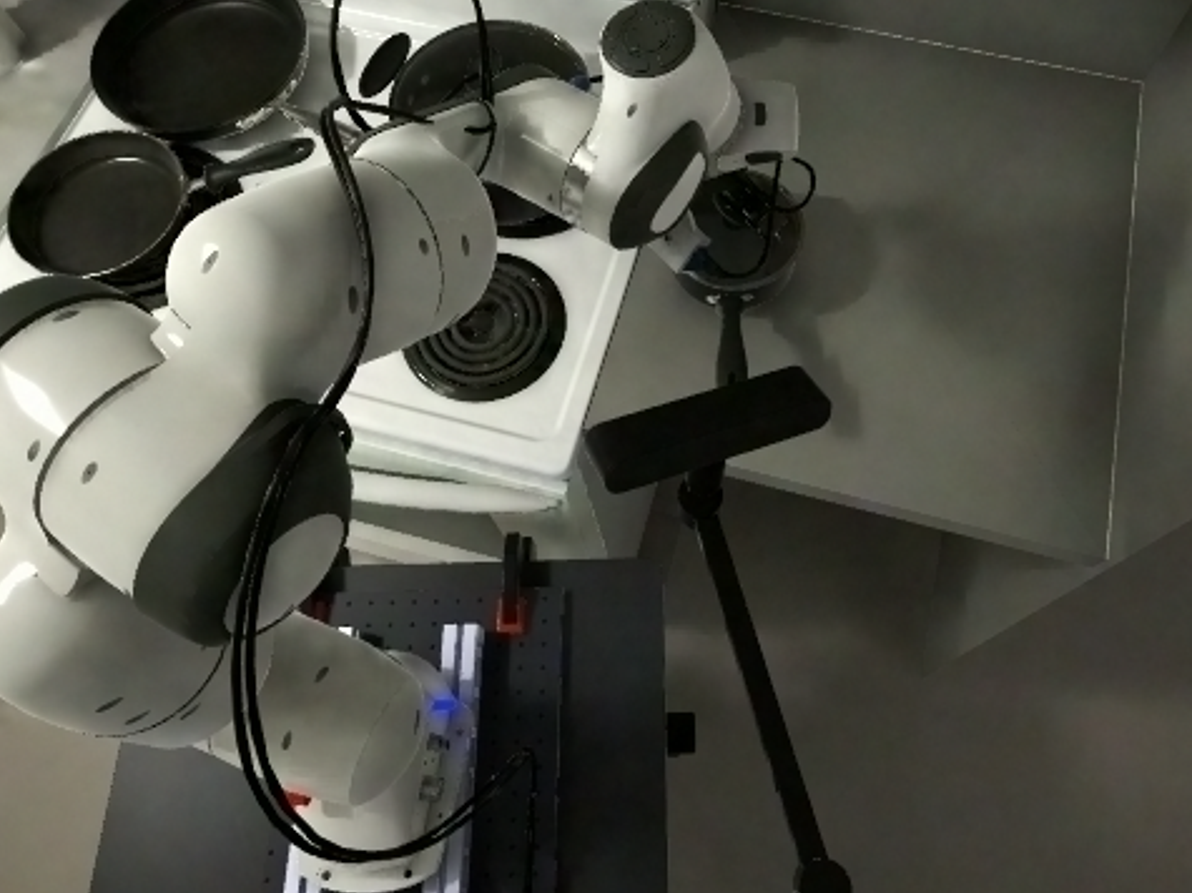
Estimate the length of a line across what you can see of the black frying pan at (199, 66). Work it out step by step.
Real size ≈ 27.6 cm
Edges: (90, 62), (308, 48)
Apparent size = √((308 − 90)² + (62 − 48)²) = 218 px
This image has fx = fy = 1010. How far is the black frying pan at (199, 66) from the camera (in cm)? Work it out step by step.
Depth = focal length × real size / apparent size = 1010 × 27.6 / 218 = 127.9 cm
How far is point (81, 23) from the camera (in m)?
1.360
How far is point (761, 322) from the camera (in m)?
1.142
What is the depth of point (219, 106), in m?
1.278
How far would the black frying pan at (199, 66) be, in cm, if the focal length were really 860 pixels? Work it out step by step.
Depth = focal length × real size / apparent size = 860 × 27.6 / 218 = 108.9 cm
